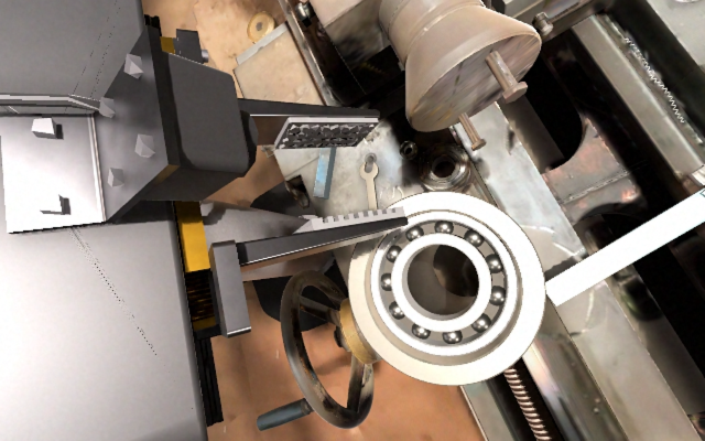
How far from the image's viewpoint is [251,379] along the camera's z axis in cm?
121.8

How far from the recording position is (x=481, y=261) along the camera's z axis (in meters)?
0.160

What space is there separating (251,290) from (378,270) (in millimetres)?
1166

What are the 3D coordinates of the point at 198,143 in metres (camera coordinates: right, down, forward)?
(-0.029, -0.014, 0.064)

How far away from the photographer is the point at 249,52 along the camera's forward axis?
1.482 feet

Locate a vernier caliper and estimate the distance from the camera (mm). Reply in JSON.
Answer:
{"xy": [599, 261], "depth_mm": 263}

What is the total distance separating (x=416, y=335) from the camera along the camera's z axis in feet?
0.559

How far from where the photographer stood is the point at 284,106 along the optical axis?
0.394ft

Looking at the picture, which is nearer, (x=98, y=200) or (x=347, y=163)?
(x=98, y=200)

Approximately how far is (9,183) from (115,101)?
0.093 feet

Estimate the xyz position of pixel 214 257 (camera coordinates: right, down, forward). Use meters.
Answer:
(-0.037, 0.010, 0.092)

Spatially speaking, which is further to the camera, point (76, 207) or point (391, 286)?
point (391, 286)

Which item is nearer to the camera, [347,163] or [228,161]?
[228,161]

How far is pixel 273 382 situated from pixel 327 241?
1.239m

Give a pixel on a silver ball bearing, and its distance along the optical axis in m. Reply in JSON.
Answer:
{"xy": [389, 268], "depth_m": 0.182}

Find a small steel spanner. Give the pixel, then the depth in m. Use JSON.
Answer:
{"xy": [371, 203], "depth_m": 0.370}

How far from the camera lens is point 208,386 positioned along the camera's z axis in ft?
0.349

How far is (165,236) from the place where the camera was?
85mm

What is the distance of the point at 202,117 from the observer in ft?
0.217

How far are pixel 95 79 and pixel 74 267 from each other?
0.048 metres
